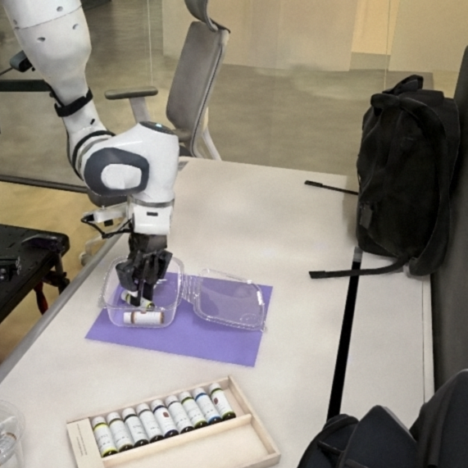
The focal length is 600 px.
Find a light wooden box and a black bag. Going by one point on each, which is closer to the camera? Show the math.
Light wooden box: pixel (180, 461), depth ≈ 90.8 cm
Black bag: pixel (416, 209), depth ≈ 127.0 cm
Compare the depths: 90.8 < 127.0
Answer: light wooden box
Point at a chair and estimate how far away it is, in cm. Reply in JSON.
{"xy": [191, 77], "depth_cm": 250.9}
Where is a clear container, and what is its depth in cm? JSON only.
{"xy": [249, 312], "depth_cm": 119.7}
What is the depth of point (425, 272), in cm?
128.2
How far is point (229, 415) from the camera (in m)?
0.954
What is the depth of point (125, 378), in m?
1.060
